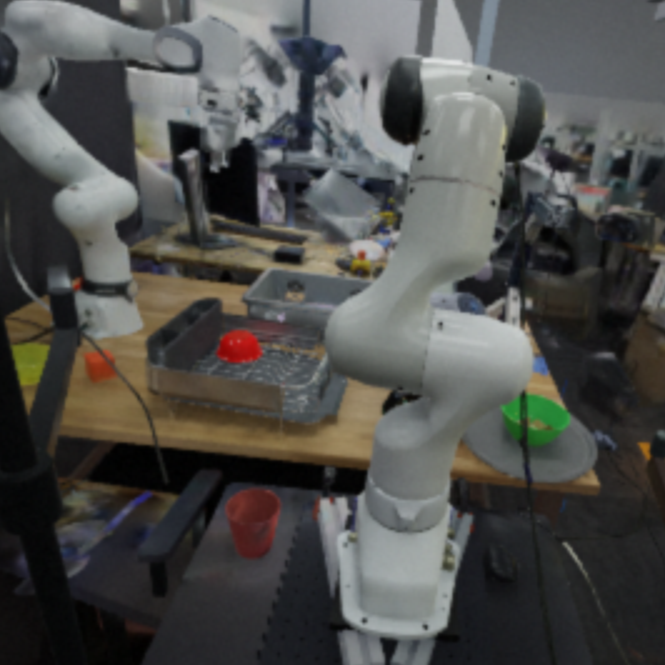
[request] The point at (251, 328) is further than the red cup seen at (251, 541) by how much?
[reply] 61.3 cm
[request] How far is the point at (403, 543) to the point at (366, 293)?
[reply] 32.6 cm
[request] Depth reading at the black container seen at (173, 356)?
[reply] 119.5 cm
